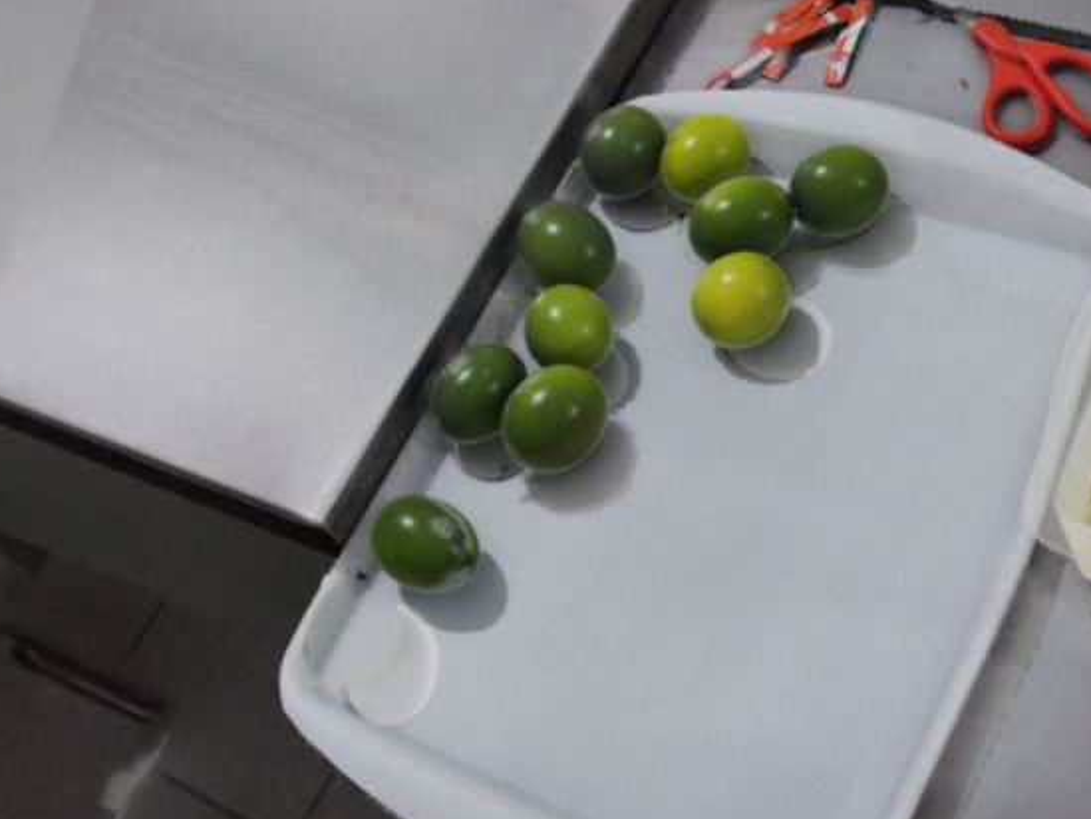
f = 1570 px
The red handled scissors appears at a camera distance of 0.874 m.
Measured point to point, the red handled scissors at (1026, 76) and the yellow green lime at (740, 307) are 0.228 m apart.
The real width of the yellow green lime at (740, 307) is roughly 0.050 m.
